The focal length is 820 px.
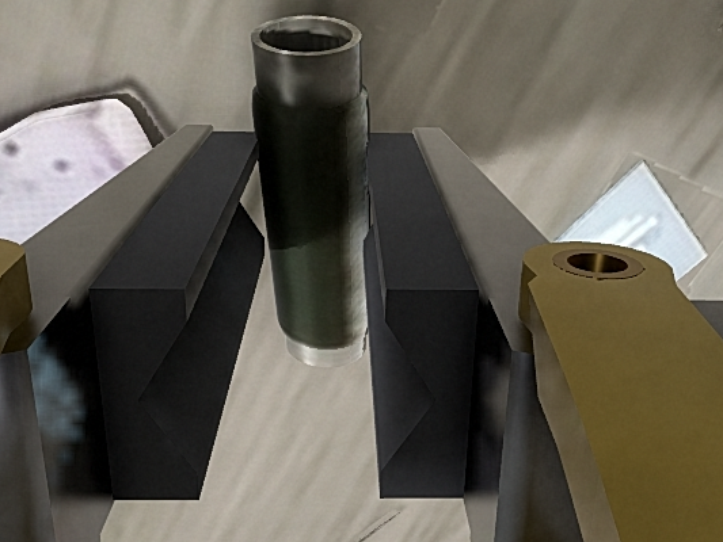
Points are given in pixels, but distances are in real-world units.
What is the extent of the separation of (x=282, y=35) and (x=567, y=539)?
8.3 centimetres

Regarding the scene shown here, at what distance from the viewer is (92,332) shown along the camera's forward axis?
2.60 inches

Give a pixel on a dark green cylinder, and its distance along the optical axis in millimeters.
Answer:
(314,65), 110 millimeters

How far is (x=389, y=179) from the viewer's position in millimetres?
100

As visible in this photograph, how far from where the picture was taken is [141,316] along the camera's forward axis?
6.6cm

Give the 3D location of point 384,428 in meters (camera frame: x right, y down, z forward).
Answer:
(0.002, 0.015, 0.076)

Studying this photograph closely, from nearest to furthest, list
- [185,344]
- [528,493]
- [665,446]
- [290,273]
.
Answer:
[665,446] → [528,493] → [185,344] → [290,273]

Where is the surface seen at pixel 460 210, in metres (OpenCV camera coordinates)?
(0.010, -0.006, 0.084)

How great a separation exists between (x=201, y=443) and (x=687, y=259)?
162 mm

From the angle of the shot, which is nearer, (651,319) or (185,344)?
(651,319)

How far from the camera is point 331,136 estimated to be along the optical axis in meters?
0.117

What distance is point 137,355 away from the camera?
0.220 feet

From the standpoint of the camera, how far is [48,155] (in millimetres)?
145

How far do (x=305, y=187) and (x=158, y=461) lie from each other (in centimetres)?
6.1

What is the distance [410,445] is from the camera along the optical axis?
0.071 m

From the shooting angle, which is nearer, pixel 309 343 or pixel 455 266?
pixel 455 266

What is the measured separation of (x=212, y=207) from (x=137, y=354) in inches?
0.96

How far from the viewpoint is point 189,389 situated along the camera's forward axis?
3.09 inches
